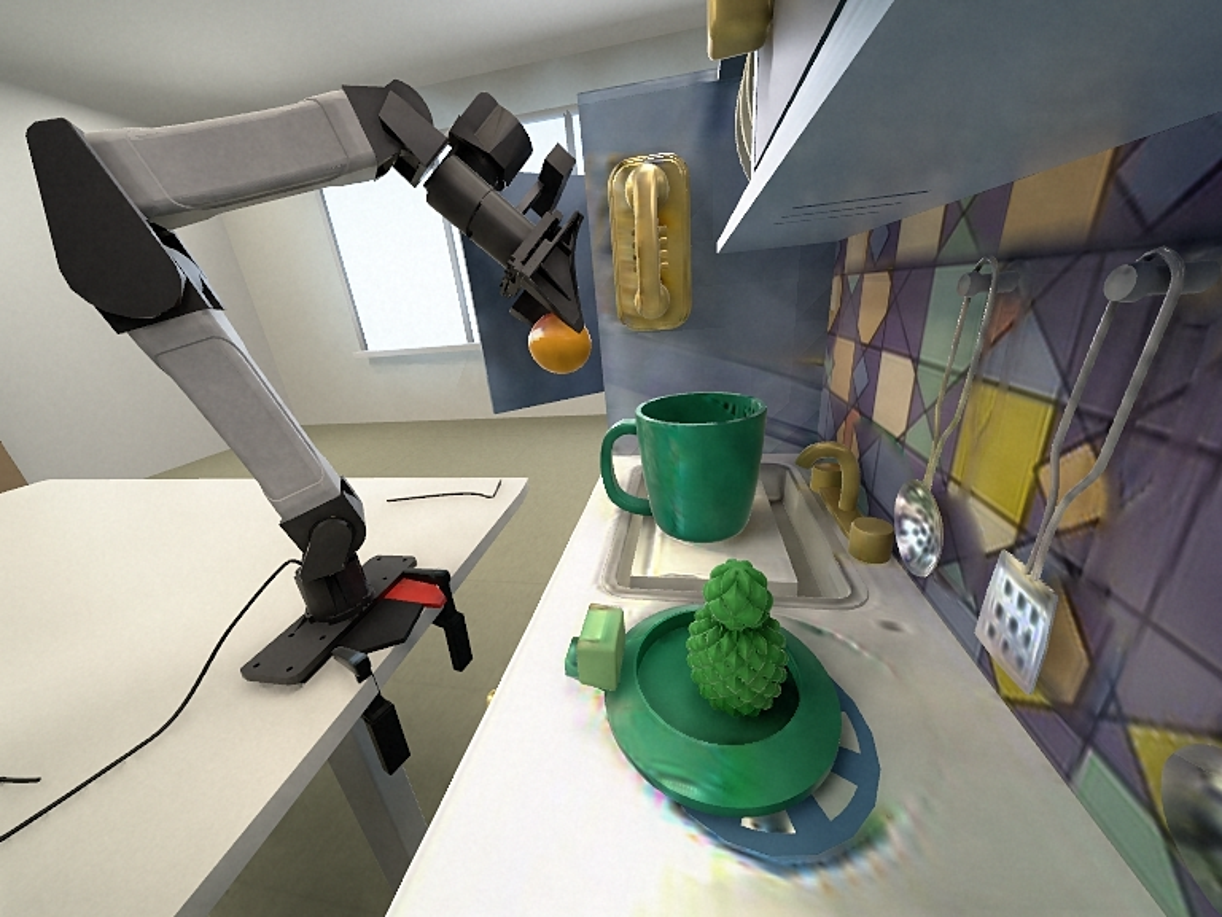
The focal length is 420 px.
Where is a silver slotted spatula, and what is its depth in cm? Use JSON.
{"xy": [1019, 650], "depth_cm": 15.3}
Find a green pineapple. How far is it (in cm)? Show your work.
Location: (729, 643)
Edges: (722, 563), (747, 714)
Span in pixels = sqrt((747 - 722)^2 + (714 - 563)^2) = 153 px
Actual span: about 6.1 cm
Depth = focal length * actual span / span in pixels = 420 * 6.1 / 153 = 16.7 cm
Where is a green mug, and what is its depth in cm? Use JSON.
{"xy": [721, 448], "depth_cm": 27.9}
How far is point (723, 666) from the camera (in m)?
0.163
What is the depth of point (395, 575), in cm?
54.3
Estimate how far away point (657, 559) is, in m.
0.308
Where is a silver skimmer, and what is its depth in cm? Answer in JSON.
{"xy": [914, 497], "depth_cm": 22.5}
